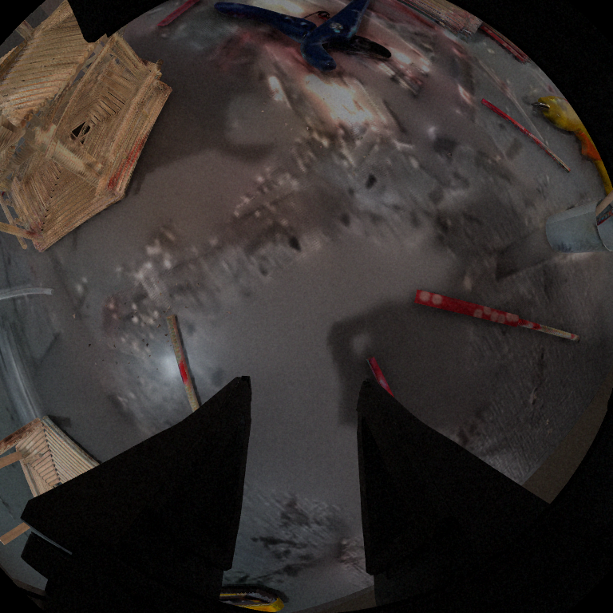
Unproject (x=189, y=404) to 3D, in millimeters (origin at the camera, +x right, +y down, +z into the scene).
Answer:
(-76, 63, 161)

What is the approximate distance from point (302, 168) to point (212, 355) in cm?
12.9

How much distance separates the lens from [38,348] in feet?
0.53

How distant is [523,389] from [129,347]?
0.29 m

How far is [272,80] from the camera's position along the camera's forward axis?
162 mm

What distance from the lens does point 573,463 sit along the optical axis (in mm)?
876

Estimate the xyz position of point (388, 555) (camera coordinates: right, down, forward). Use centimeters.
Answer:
(2.0, 6.1, 4.6)

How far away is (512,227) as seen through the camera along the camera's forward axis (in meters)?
0.16

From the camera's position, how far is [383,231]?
16.0cm

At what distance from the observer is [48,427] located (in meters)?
0.15

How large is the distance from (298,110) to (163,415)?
0.23 meters

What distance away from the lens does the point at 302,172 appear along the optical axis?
0.528 ft

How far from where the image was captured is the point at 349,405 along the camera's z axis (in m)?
0.16

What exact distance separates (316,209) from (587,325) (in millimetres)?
261

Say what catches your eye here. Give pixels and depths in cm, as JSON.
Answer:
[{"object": "loose stick", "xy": [187, 386], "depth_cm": 15.6}, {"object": "beige stick pavilion model", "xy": [127, 134], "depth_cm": 14.2}]
